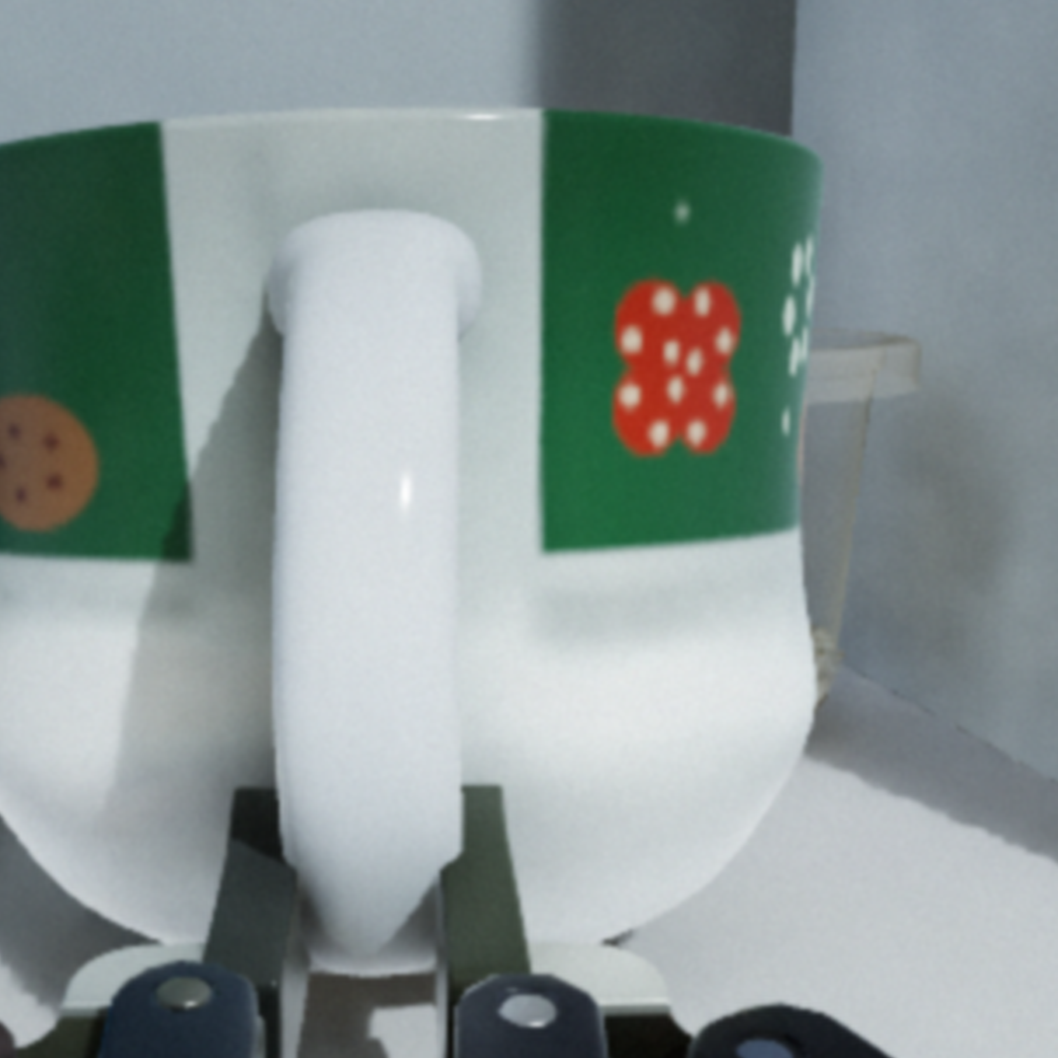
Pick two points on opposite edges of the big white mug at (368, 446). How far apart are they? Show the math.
Physical size ≈ 8.8 cm
Opposite edges: (368, 109), (368, 974)
Apparent size = 974 − 109 = 865 px
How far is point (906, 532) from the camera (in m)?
0.397
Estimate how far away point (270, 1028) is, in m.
0.160
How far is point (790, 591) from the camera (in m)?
0.235
